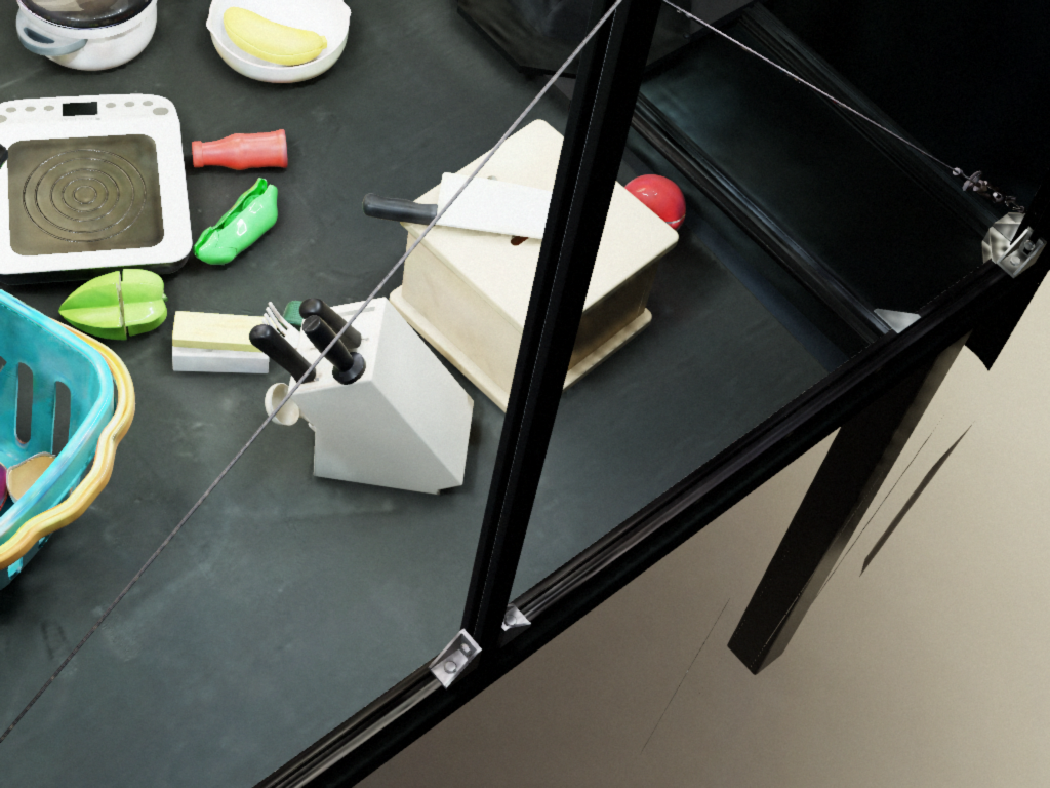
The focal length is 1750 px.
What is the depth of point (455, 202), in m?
1.276
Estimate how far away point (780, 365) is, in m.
1.380
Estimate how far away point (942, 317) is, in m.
1.404
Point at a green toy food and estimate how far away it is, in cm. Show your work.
Pixel: (137, 301)
Opposite edges: (142, 269), (148, 331)
Apparent span = sqrt((148 - 142)^2 + (331 - 269)^2) = 62 px
Physical span: about 4.6 cm
Depth = focal length * physical span / apparent span = 1750 * 4.6 / 62 = 129.8 cm
